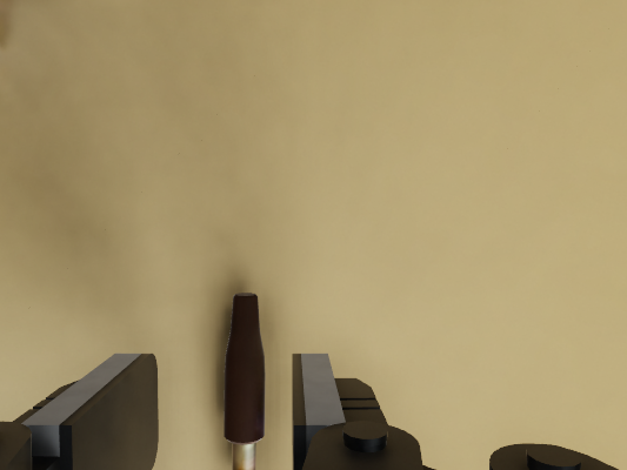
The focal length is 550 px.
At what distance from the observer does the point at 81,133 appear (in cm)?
12.4

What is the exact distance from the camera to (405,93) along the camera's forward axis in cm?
12.4

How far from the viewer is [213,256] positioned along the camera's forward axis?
0.126 m

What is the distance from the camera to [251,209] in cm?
12.5

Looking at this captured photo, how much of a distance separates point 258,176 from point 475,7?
62 millimetres

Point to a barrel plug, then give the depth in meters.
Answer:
(242,409), 0.118 meters

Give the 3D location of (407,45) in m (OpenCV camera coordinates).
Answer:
(0.021, -0.043, 0.124)

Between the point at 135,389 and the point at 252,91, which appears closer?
the point at 135,389

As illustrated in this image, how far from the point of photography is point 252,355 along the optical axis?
0.389 ft

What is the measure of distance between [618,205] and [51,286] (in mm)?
132

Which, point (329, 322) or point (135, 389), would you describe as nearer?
point (135, 389)

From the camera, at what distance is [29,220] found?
12.4cm

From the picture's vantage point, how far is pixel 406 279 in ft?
0.415

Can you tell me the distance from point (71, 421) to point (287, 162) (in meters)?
0.073

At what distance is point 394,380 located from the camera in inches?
5.03

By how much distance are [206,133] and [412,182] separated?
0.158 feet

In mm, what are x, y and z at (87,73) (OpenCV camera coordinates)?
(-51, -37, 123)
